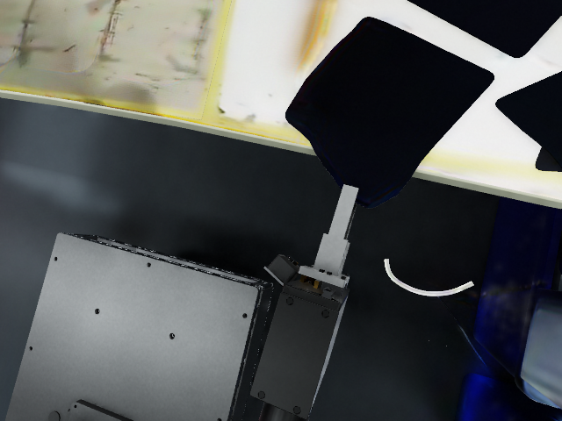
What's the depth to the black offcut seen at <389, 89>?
Seen from the camera, the black offcut seen at <389, 89> lies at a depth of 349 millimeters.
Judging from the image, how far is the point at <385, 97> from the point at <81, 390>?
A straight line from the point at <385, 97> to the point at <81, 390> would be 856 millimeters long.
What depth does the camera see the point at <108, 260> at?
The distance between the lens and the point at <108, 260> is 827 millimeters.
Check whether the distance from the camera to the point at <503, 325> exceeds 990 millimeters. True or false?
false
